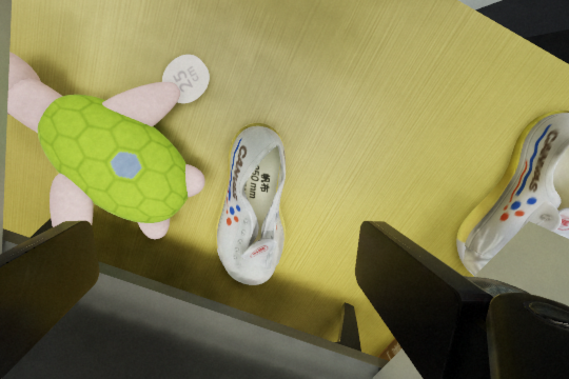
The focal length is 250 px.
Operator: right of the claw: pixel (87, 295)?
Robot: No.
Operator: does the gripper need to shift right to line up with pixel (198, 374)
Robot: No.
Operator: What is the Euclidean distance from the gripper fingertips to the white canvas shoe located at (236, 241) (meters)? Number only.
Robot: 0.24
Operator: How much farther forward along the gripper's axis is pixel (87, 295) than the fingertips (meters)? Number only.
Robot: 0.15
Operator: depth of pixel (198, 374)
Give it in meters. Number only.
Robot: 0.32
